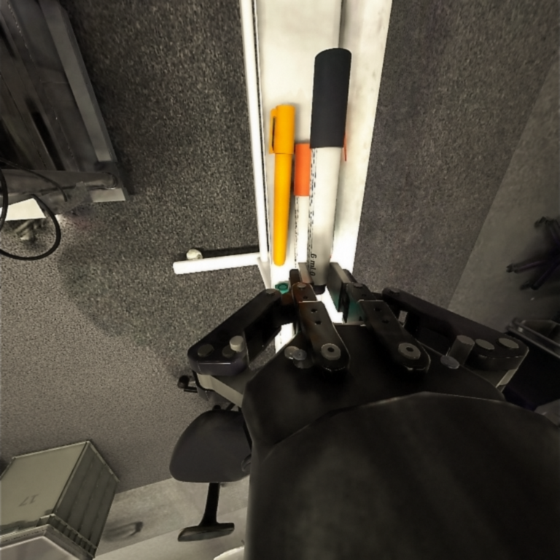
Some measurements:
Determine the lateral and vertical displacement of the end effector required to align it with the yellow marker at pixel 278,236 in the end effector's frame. left by 1.2 in, then up by 0.5 in
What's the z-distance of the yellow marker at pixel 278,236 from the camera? 8.5 in
